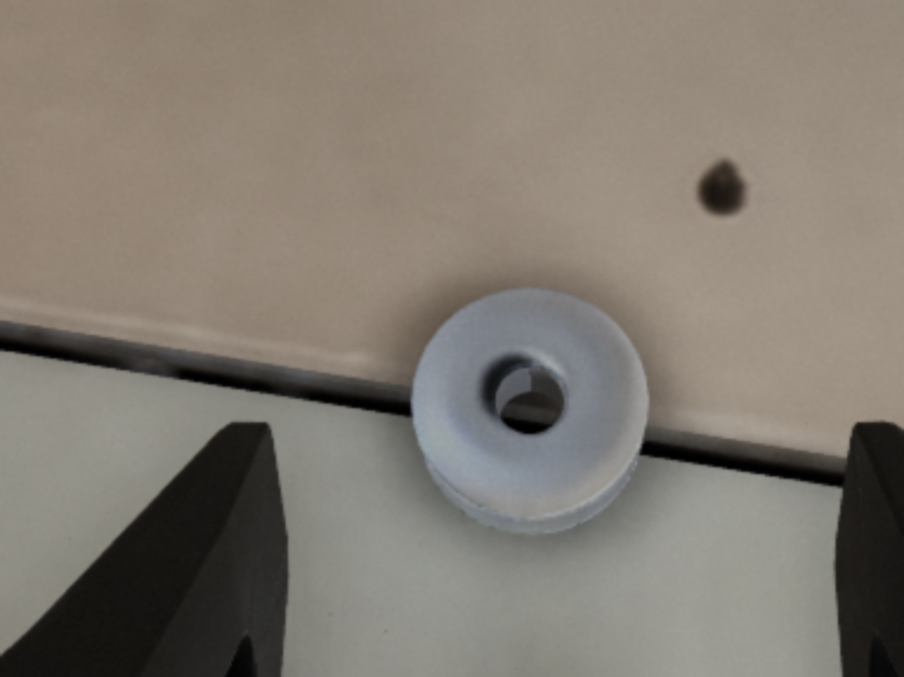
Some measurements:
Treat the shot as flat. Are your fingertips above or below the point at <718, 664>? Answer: above
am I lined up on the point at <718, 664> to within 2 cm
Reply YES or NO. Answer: NO
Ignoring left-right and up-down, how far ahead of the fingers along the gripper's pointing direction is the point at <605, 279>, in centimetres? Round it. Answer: 5 cm
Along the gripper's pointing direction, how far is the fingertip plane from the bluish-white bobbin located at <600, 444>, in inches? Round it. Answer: 1 in
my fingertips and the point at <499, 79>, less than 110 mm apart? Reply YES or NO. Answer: YES
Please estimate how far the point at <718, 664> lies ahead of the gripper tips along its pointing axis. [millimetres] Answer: 14 mm
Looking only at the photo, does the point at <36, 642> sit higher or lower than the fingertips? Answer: lower
